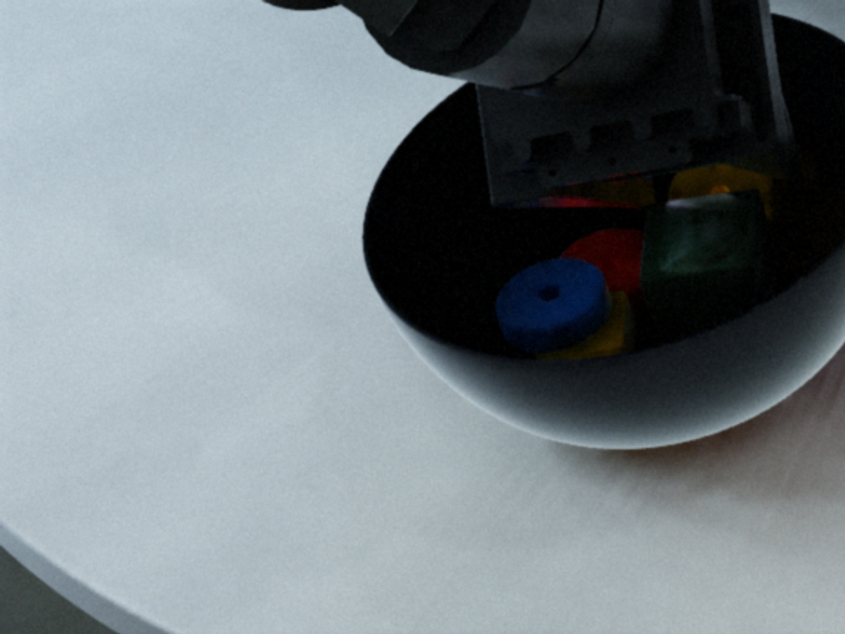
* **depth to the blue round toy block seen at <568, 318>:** 4.1 feet.
